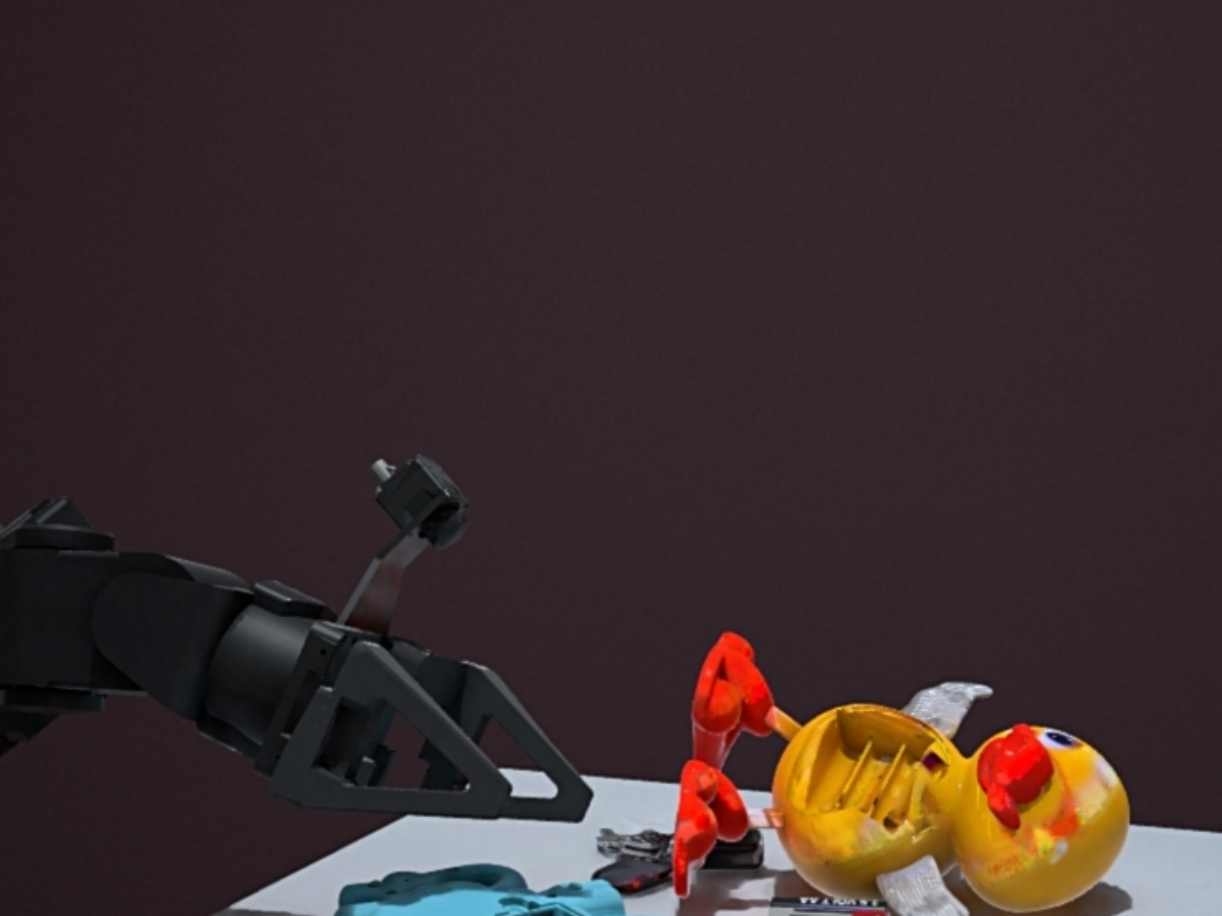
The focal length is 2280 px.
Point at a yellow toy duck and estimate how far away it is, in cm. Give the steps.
Location: (840, 789)
Opposite edges: (688, 763), (1129, 820)
Span in pixels = sqrt((1129 - 688)^2 + (820 - 763)^2) = 445 px
Real span: about 18.7 cm
Depth = focal length * real span / span in pixels = 2280 * 18.7 / 445 = 95.8 cm
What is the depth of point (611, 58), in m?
2.21
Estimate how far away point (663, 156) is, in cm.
221.6
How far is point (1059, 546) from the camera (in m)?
2.14
